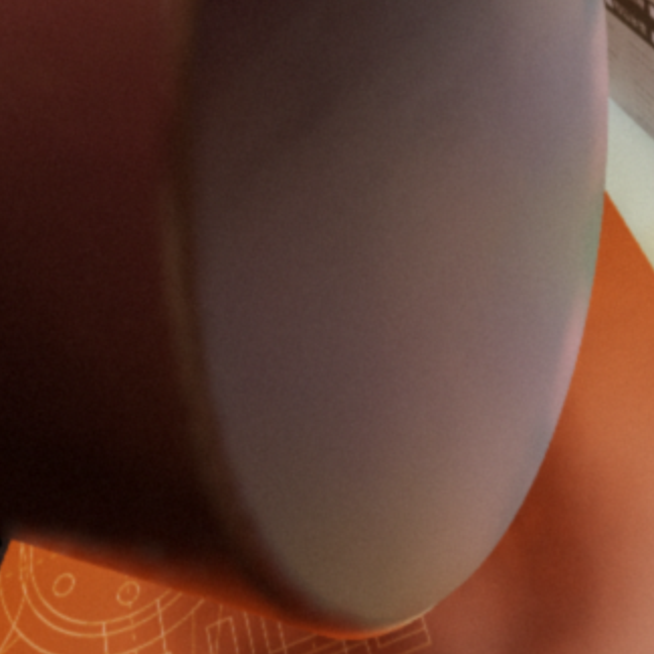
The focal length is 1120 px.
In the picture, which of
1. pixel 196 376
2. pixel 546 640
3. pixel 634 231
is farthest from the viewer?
pixel 634 231

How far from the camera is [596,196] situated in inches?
6.72

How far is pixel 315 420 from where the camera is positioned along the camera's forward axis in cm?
10.5

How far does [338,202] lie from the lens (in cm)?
10.5

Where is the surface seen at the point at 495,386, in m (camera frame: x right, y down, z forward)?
(0.021, 0.008, 0.143)

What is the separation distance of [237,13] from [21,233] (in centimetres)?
2.5

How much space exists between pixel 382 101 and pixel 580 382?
346 millimetres

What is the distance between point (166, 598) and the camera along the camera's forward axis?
44.8 cm

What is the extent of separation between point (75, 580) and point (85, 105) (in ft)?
1.343

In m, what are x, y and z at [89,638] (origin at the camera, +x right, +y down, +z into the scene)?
(-0.094, 0.123, 0.450)

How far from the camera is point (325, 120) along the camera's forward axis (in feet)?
0.332

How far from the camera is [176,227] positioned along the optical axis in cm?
8.6

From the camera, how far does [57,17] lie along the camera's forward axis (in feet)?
0.293

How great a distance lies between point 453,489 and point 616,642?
0.269 m

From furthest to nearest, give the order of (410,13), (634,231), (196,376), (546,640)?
1. (634,231)
2. (546,640)
3. (410,13)
4. (196,376)

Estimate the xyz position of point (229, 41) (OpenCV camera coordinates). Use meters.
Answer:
(-0.008, -0.022, 0.088)

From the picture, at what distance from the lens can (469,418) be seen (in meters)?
0.137

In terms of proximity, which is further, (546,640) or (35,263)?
(546,640)

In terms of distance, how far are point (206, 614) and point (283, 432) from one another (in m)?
0.354

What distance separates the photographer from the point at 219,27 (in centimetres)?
8.6

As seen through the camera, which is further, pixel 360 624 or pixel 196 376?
pixel 360 624

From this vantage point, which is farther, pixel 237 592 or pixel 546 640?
pixel 546 640
